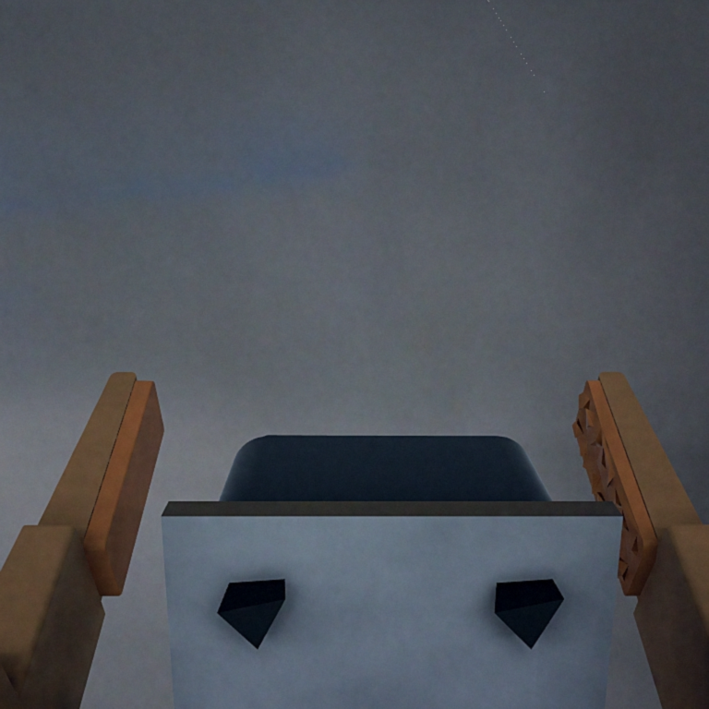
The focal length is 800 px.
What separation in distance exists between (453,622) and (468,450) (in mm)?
15

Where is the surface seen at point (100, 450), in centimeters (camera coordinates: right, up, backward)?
(-3.9, -1.4, -12.2)

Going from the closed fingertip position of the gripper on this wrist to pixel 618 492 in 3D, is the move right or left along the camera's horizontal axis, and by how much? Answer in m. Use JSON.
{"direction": "right", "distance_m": 0.037}

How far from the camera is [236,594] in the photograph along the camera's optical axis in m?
0.047

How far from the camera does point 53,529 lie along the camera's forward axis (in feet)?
0.344

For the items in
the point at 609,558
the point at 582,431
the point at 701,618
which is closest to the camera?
the point at 609,558

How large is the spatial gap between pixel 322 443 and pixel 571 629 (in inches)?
0.90

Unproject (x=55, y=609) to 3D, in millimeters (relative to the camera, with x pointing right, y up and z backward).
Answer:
(-37, -31, -99)

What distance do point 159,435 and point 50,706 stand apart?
0.166 feet

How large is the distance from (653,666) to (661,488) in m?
0.024

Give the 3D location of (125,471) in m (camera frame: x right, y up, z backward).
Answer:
(-0.034, -0.017, -0.119)

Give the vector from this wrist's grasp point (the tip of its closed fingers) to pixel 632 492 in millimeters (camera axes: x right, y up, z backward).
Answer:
(38, -11, 24)

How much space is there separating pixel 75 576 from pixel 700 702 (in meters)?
0.080

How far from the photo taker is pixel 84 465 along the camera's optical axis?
11.9cm

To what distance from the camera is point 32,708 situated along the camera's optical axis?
0.092 meters

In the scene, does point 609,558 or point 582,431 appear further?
point 582,431

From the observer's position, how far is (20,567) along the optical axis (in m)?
0.100

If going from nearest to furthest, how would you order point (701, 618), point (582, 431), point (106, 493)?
point (701, 618)
point (106, 493)
point (582, 431)

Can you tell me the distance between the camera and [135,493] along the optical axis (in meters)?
0.124

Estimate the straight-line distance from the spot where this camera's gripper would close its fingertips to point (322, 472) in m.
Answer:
0.082

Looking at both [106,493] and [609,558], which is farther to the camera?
[106,493]

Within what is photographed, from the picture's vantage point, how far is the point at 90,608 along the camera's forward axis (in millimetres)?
112

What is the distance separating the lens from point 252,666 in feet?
0.162

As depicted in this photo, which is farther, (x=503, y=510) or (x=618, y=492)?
(x=618, y=492)

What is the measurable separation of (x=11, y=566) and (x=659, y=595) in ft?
0.278

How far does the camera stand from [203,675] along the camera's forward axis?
0.163 feet
